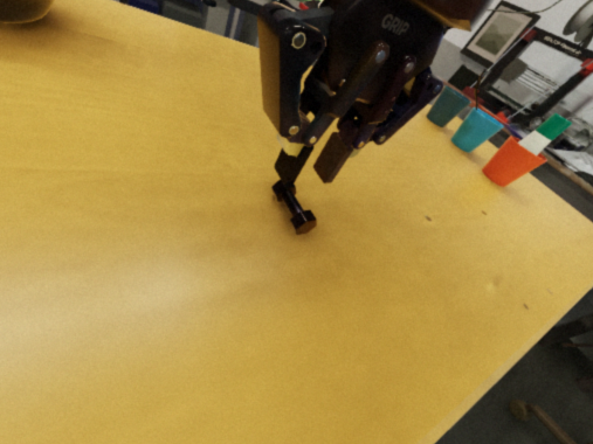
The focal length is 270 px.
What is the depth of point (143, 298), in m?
0.142
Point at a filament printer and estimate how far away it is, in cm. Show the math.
Position in the image: (507, 69)
Edge pixels: (531, 24), (581, 82)
Apparent size = √((581 − 531)² + (82 − 24)²) = 77 px
True size ≈ 41.2 cm
Distance from the camera = focal length × true size ÷ apparent size = 270 × 41.2 ÷ 77 = 144.5 cm
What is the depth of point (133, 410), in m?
0.111
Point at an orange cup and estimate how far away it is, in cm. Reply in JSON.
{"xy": [507, 170], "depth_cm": 53.0}
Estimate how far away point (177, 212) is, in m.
0.188
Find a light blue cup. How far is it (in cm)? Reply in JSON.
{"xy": [473, 126], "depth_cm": 59.7}
